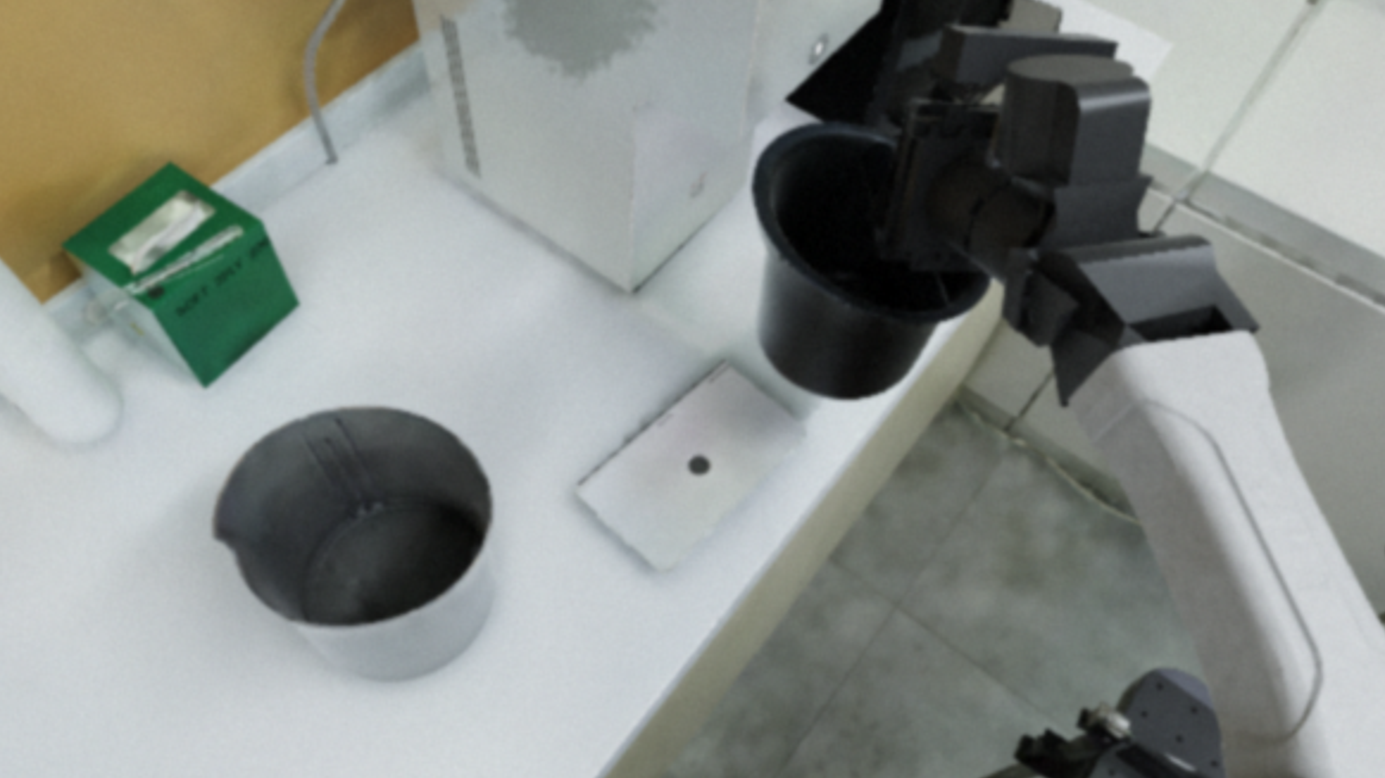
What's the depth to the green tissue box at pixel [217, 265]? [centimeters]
78.7

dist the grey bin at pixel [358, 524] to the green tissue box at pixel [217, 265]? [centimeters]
23.7

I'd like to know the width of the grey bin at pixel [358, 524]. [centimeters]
20.7

